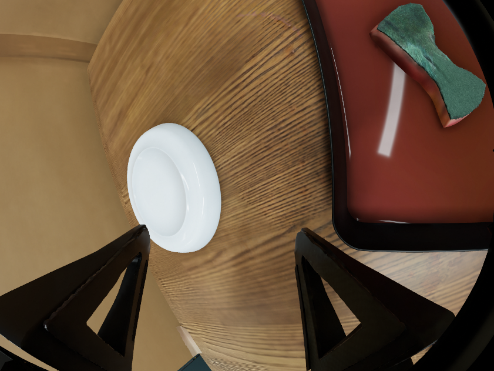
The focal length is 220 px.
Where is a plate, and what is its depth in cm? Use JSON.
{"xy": [187, 207], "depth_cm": 24.1}
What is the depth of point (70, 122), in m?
0.367
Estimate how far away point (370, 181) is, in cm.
14.0
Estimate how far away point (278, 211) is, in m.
0.203
